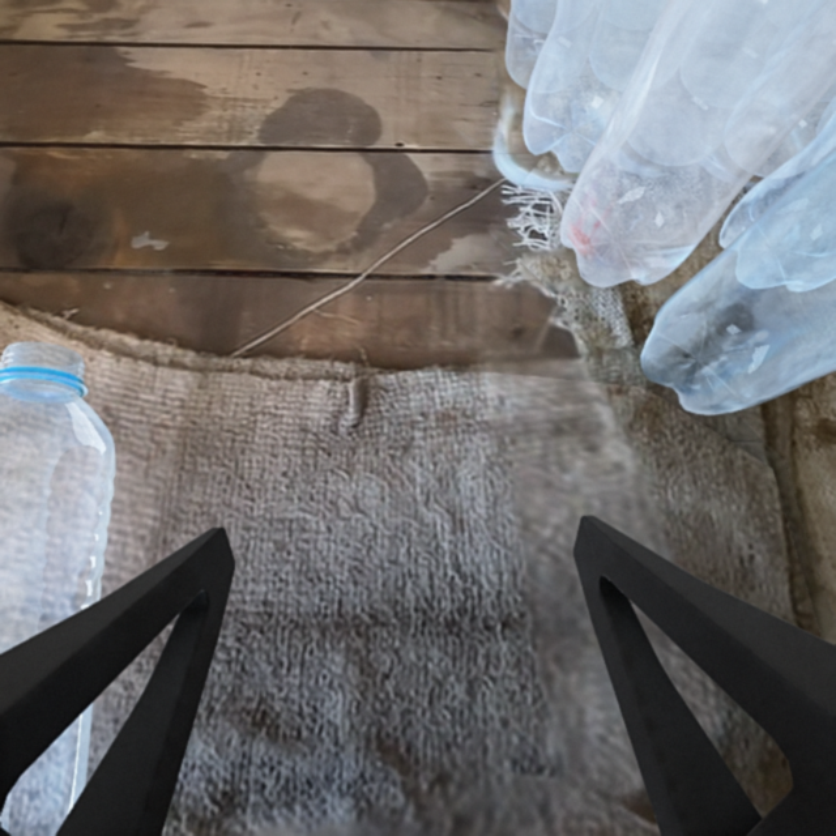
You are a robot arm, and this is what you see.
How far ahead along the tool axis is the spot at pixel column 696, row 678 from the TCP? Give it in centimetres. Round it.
2 cm

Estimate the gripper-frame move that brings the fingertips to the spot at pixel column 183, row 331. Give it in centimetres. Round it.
Left: 12 cm / up: 1 cm / forward: 16 cm

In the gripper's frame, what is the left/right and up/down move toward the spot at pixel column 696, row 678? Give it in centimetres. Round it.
Right: 13 cm / down: 11 cm

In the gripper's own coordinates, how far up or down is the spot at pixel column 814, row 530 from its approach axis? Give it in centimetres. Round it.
Down: 7 cm

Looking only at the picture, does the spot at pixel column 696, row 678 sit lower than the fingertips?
Yes

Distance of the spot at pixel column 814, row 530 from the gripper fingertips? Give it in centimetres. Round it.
22 cm

